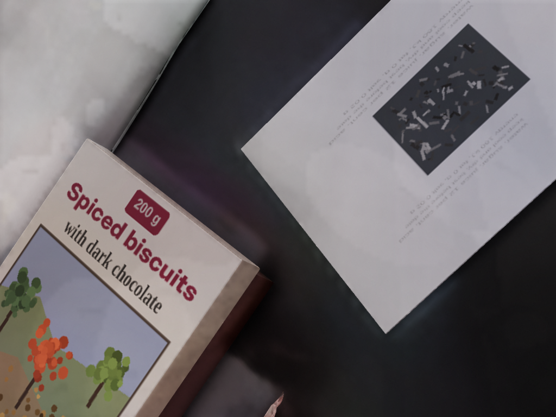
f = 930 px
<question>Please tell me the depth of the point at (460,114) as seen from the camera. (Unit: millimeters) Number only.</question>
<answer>433</answer>
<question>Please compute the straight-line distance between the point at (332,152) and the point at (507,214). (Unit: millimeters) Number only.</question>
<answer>95</answer>
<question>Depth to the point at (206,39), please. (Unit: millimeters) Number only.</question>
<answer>526</answer>
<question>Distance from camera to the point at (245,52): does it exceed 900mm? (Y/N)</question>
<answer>N</answer>
